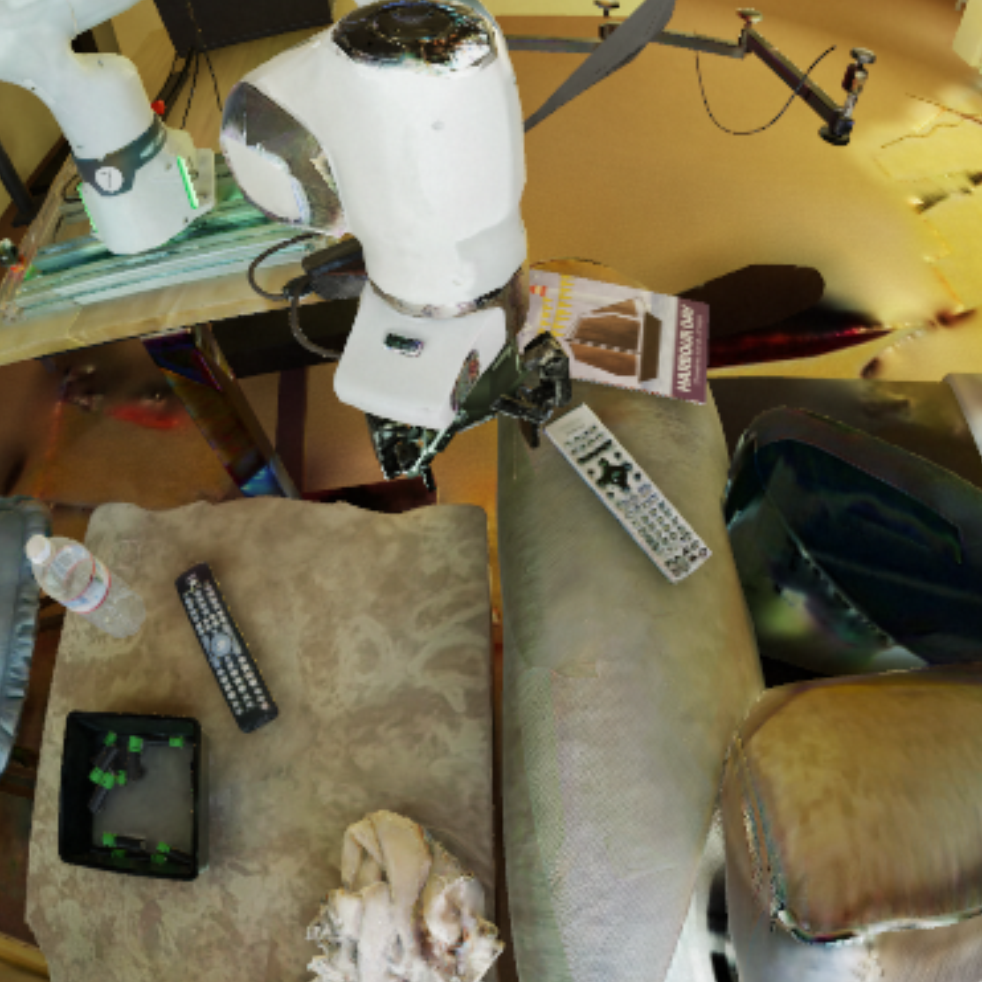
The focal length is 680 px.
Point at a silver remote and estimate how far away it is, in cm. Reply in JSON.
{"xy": [660, 543], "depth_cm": 57.6}
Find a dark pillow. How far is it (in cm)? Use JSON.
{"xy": [829, 586], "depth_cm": 61.9}
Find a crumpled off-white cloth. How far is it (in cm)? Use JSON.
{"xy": [393, 930], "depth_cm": 46.6}
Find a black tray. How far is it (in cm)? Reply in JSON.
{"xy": [136, 811], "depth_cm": 56.5}
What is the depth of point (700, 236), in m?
1.907
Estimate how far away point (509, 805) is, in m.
0.518
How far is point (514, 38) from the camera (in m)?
0.862
